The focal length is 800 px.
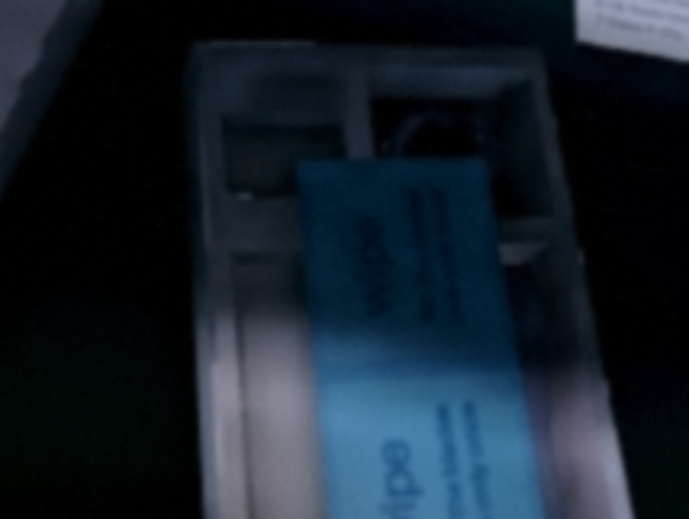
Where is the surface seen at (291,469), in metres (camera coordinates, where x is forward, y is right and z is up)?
(0.188, -0.013, -0.047)

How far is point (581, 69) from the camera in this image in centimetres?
25.9

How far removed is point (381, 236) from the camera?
0.20 m

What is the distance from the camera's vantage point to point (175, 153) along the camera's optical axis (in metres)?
0.22

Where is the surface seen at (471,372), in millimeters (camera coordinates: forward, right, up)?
(200, 29, -26)

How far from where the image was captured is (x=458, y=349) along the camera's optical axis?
20.0 centimetres

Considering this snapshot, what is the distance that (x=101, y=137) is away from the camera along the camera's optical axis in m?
0.21

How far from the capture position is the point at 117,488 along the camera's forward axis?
195 millimetres

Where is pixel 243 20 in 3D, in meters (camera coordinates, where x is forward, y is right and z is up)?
(0.230, -0.030, 0.071)

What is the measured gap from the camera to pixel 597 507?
0.21 m

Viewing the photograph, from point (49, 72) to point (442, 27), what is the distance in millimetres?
122

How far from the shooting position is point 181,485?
0.654 ft

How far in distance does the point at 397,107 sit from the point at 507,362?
77 mm

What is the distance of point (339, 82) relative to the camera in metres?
0.21
